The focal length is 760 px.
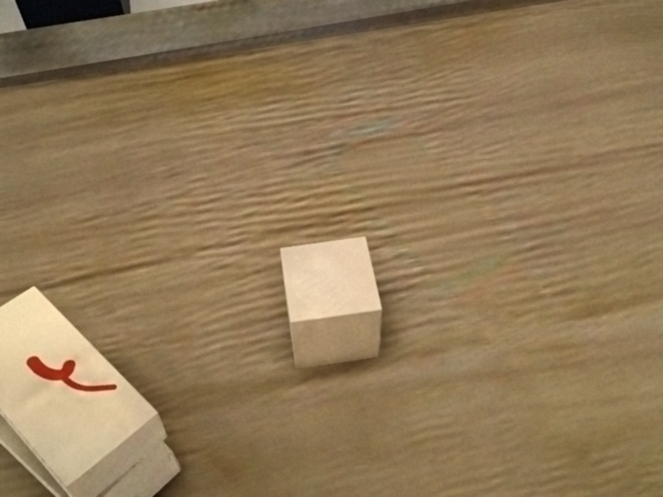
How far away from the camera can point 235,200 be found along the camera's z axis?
0.998 ft

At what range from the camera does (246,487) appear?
0.232 metres

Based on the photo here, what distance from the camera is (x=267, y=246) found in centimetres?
29.0

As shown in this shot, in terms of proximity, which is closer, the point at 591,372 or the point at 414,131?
the point at 591,372

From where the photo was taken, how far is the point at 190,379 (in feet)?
0.839

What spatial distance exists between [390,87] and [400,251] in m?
0.094

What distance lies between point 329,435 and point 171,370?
59 millimetres

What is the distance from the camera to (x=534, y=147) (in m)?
0.319

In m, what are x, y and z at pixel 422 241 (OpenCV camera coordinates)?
(0.035, -0.003, 0.290)

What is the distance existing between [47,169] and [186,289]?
0.090 m

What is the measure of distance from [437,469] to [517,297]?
0.073 meters

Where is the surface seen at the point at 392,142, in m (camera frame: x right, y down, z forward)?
(0.026, -0.045, 0.322)

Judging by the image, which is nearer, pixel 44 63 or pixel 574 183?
pixel 574 183

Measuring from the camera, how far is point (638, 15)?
37.3cm

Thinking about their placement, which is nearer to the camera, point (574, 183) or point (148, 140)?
point (574, 183)

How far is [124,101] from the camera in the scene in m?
0.342

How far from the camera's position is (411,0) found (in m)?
0.384

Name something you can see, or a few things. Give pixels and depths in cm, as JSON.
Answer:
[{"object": "cream block", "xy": [337, 307], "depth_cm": 23.6}]
